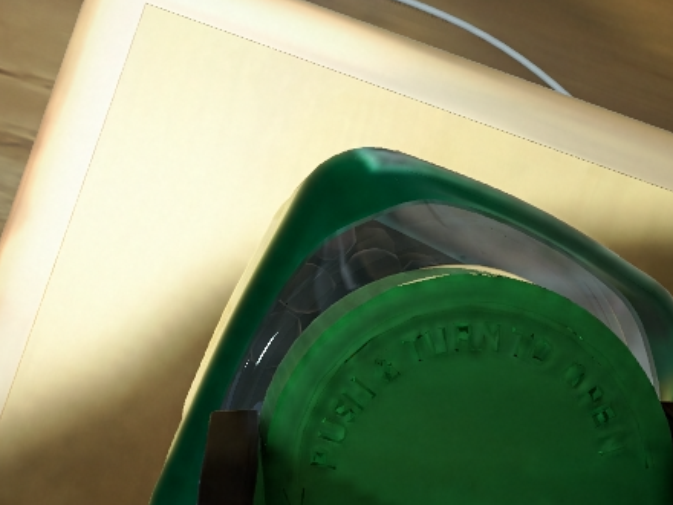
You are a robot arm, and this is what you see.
* **point (398,499) range from camera:** 0.150 meters
* **point (208,162) ↔ point (398,499) distance:** 0.297 meters
* **spatial distance point (581,427) to point (190,143):** 0.303 meters
* **more distant: point (208,162) or point (581,427):** point (208,162)
* **d_depth(point (190,143), point (283,381)):** 0.280 meters
* **3D distance between point (179,106) and point (193,8):** 0.040 meters
* **sensor-to-point (193,8) distance:** 0.433 meters
